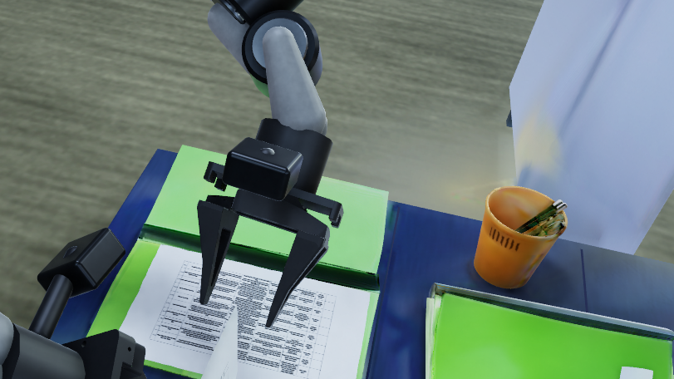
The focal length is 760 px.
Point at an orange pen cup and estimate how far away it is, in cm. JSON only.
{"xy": [523, 256], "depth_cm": 110.3}
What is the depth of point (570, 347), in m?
1.04
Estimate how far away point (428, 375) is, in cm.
101.9
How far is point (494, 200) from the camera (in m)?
1.16
